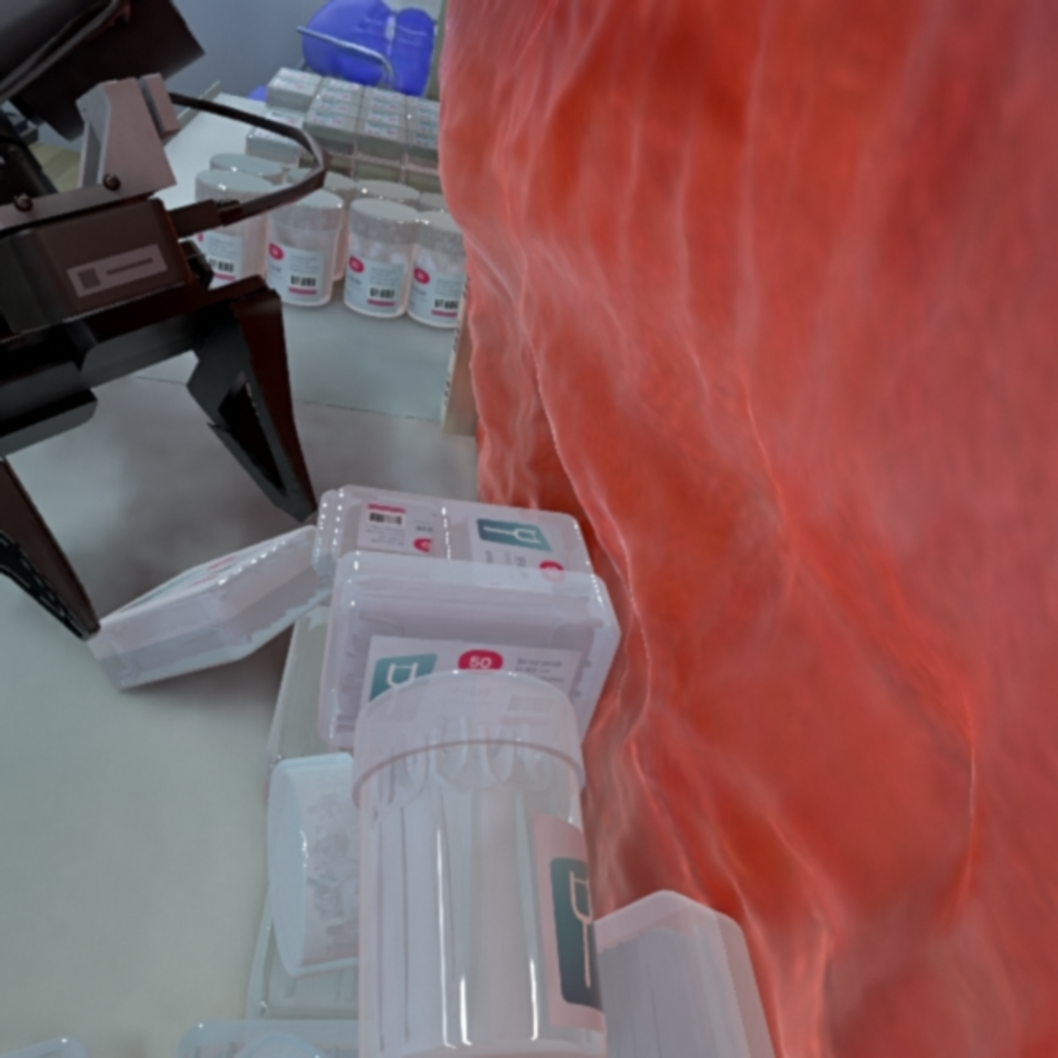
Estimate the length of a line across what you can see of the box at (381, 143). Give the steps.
Actual span: about 5.5 cm
Edge pixels: (355, 138), (406, 148)
Apparent span = sqrt((406 - 355)^2 + (148 - 138)^2) = 52 px
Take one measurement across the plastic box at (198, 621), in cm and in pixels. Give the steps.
Actual span: about 9.2 cm
Edge pixels: (102, 670), (331, 556)
Apparent span = sqrt((331 - 102)^2 + (670 - 556)^2) = 256 px
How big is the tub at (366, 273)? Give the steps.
Actual span: about 5.4 cm
Edge pixels: (370, 315), (382, 244)
Apparent span = sqrt((382 - 370)^2 + (315 - 244)^2) = 72 px
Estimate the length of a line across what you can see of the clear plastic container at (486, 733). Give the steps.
Actual span: about 5.0 cm
Edge pixels: (354, 744), (576, 726)
Apparent span = sqrt((576 - 354)^2 + (744 - 726)^2) = 223 px
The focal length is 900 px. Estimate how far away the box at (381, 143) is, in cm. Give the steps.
Depth = focal length * actual span / apparent span = 900 * 5.5 / 52 = 95.2 cm
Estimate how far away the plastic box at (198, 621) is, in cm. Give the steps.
Depth = focal length * actual span / apparent span = 900 * 9.2 / 256 = 32.3 cm
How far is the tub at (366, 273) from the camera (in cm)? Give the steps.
Depth = focal length * actual span / apparent span = 900 * 5.4 / 72 = 67.5 cm
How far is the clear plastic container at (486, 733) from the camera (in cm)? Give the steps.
Depth = focal length * actual span / apparent span = 900 * 5.0 / 223 = 20.2 cm
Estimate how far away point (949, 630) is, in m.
0.095
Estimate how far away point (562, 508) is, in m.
0.377
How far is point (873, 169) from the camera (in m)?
0.093
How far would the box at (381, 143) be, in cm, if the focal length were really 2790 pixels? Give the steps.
Depth = focal length * actual span / apparent span = 2790 * 5.5 / 52 = 295.1 cm
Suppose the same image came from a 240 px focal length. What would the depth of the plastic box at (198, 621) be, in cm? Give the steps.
Depth = focal length * actual span / apparent span = 240 * 9.2 / 256 = 8.6 cm
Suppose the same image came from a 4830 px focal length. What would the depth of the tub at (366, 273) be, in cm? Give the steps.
Depth = focal length * actual span / apparent span = 4830 * 5.4 / 72 = 362.2 cm
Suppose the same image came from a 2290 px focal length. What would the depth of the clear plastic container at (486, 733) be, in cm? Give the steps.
Depth = focal length * actual span / apparent span = 2290 * 5.0 / 223 = 51.3 cm
